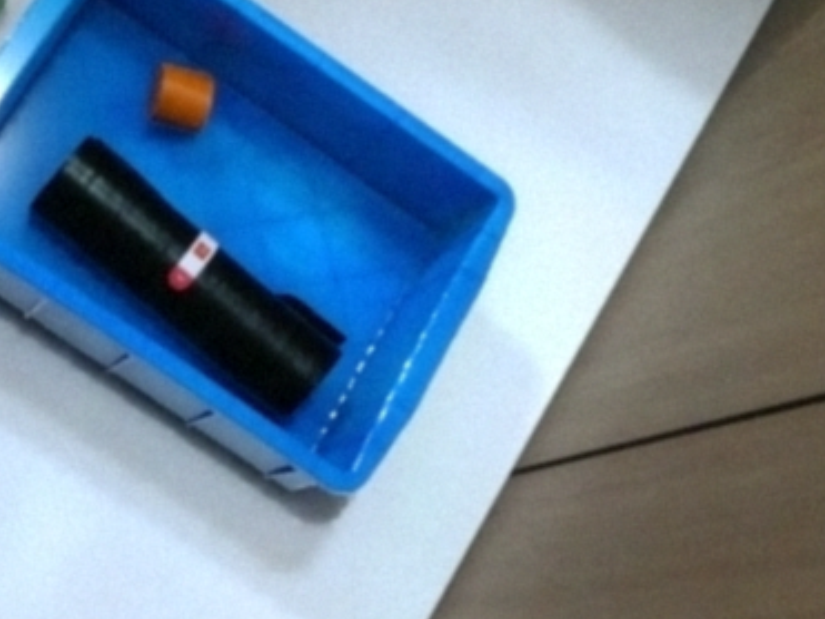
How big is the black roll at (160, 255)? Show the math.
Actual size ≈ 16.0 cm
Edge pixels: (55, 171), (320, 383)
Size in the image = √((320 - 55)² + (383 - 171)²) = 339 px
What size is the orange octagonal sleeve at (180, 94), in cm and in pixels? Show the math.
Actual size ≈ 3.0 cm
Edge pixels: (172, 128), (187, 69)
Size in the image = √((187 - 172)² + (128 - 69)²) = 61 px
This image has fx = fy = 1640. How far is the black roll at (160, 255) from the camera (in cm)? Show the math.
Distance from the camera = focal length · actual size / size in the image = 1640 · 16.0 / 339 = 77.4 cm
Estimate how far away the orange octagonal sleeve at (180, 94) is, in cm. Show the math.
Distance from the camera = focal length · actual size / size in the image = 1640 · 3.0 / 61 = 80.7 cm
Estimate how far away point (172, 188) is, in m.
0.823
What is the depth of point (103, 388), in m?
0.798
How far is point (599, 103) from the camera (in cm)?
91.1
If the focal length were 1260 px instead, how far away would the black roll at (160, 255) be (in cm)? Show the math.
Distance from the camera = focal length · actual size / size in the image = 1260 · 16.0 / 339 = 59.5 cm
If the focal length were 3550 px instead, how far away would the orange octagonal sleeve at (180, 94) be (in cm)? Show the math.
Distance from the camera = focal length · actual size / size in the image = 3550 · 3.0 / 61 = 174.6 cm
